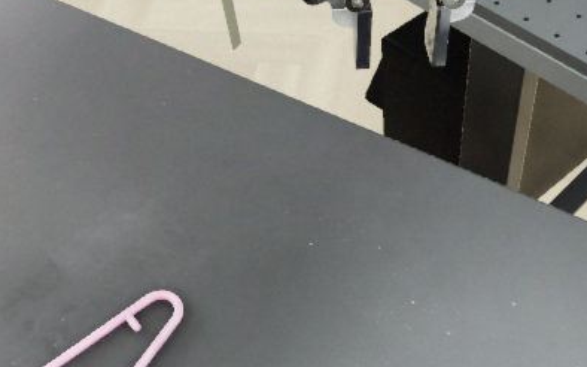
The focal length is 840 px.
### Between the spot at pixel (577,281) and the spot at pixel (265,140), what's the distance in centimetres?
approximately 29.4 cm

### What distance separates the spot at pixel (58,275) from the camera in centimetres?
approximately 68.8 cm

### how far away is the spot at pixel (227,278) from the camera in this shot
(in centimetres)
approximately 66.8 cm

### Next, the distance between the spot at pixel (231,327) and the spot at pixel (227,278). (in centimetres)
approximately 4.4 cm

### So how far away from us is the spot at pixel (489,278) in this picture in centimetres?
approximately 64.0 cm

